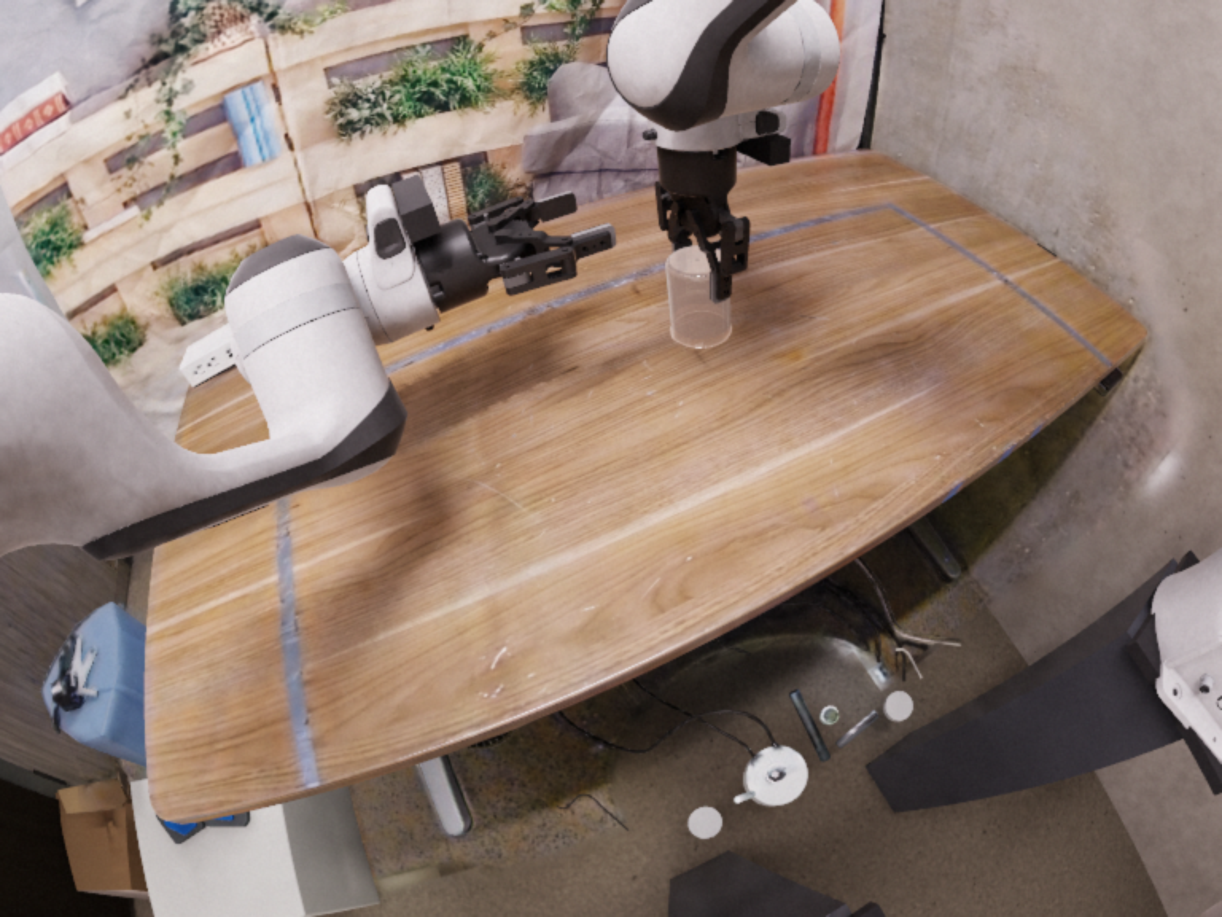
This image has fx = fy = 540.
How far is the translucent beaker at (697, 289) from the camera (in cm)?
60.3
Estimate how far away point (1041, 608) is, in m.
0.979
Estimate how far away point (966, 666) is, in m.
1.089
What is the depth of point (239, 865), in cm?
68.8
